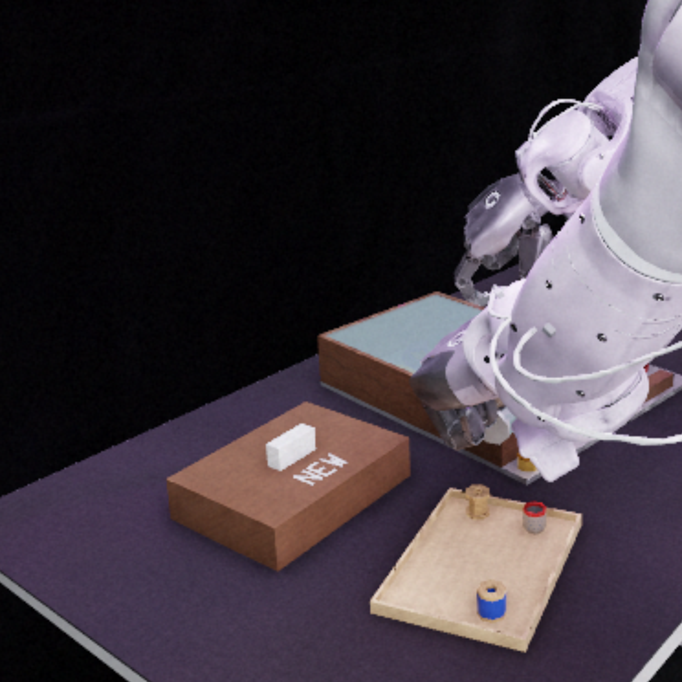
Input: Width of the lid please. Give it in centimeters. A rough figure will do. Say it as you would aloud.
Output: nineteen centimetres
